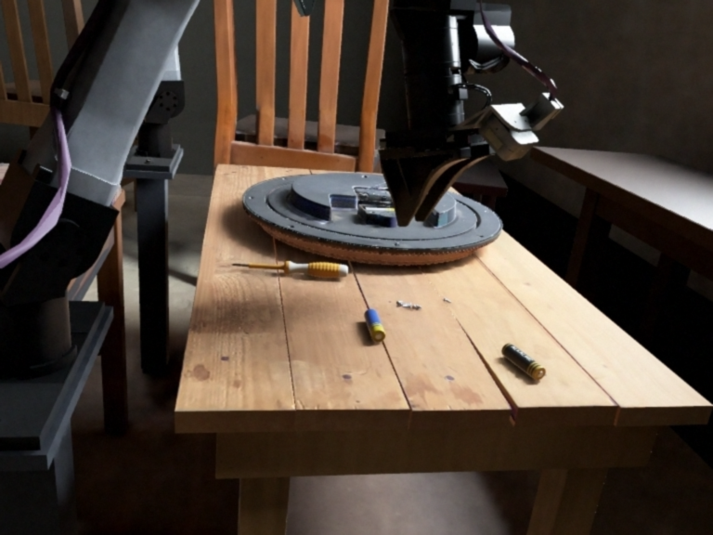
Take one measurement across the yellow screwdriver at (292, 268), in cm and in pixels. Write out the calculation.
Physical span ≈ 11.9 cm
Endpoints: (248, 267), (348, 270)
Span in pixels = sqrt((348 - 248)^2 + (270 - 267)^2) = 100 px
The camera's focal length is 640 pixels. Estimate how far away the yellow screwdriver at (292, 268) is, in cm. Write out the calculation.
Depth = focal length * physical span / span in pixels = 640 * 11.9 / 100 = 76.2 cm
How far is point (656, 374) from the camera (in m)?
0.626
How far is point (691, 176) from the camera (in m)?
1.196
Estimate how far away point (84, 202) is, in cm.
45.3
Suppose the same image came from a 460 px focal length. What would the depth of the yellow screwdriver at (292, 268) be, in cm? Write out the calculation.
Depth = focal length * physical span / span in pixels = 460 * 11.9 / 100 = 54.7 cm
